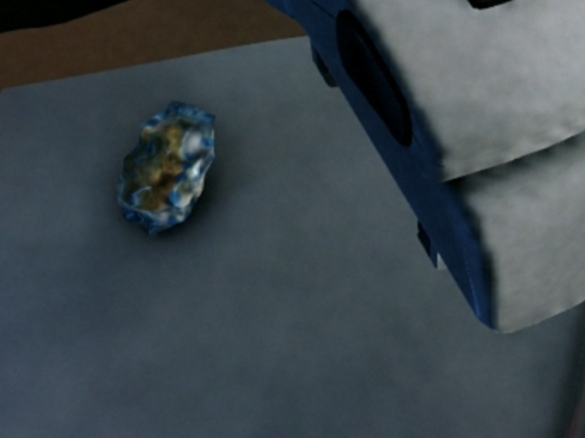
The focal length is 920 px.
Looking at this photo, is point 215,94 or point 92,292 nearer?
point 92,292

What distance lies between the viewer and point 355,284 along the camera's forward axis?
1.552ft

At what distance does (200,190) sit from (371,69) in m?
0.30

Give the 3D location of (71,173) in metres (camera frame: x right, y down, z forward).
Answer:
(-0.128, -0.026, 0.525)

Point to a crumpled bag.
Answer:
[179,159]

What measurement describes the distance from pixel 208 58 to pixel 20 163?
0.13 m

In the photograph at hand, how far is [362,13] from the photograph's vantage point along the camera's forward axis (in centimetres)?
19.5

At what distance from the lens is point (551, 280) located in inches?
9.46

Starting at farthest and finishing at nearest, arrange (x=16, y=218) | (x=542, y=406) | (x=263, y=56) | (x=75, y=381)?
1. (x=263, y=56)
2. (x=16, y=218)
3. (x=75, y=381)
4. (x=542, y=406)

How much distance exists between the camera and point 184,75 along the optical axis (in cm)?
55.0

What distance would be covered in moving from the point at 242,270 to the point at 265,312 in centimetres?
2.7

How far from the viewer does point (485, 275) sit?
0.749 feet

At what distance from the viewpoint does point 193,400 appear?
452 millimetres

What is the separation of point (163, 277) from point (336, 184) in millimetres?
106

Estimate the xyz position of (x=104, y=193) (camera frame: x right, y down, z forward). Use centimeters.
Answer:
(-10.6, -1.5, 51.6)

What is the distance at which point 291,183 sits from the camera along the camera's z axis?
1.660 ft

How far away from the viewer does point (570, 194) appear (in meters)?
0.22

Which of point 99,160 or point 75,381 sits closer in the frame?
point 75,381
